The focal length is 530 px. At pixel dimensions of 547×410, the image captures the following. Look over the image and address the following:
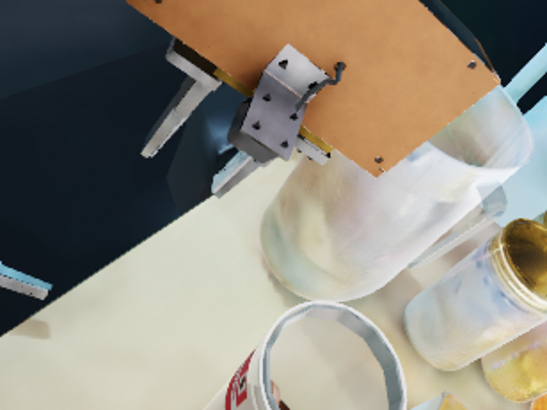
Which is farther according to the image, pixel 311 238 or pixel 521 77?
pixel 521 77

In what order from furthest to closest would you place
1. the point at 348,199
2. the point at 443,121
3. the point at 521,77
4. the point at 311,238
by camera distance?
the point at 521,77 → the point at 311,238 → the point at 348,199 → the point at 443,121

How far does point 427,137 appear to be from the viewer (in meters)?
0.27

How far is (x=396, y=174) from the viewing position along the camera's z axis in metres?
0.41

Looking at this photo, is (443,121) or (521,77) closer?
(443,121)

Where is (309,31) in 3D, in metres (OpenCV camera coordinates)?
(0.016, -0.077, 0.231)

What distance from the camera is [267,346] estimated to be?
12.29 inches

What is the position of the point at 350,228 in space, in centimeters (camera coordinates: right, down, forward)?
(6.7, 2.0, 46.1)

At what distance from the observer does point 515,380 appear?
0.56 meters

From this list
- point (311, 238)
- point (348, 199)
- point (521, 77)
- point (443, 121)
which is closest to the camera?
point (443, 121)

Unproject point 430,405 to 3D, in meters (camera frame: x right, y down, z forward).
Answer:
(0.141, 0.179, 0.478)

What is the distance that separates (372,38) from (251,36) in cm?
5.4

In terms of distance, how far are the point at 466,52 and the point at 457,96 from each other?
0.02m

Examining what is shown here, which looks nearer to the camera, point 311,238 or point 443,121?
point 443,121

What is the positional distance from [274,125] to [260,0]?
0.176 feet

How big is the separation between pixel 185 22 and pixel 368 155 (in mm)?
114

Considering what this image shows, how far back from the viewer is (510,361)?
0.56 metres

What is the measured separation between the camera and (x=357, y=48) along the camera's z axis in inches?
9.30

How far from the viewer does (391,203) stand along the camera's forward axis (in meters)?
0.42

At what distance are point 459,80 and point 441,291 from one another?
1.116 ft

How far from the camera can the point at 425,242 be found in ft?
1.60

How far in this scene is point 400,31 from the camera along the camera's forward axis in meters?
0.23

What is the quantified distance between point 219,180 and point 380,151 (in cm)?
9.9
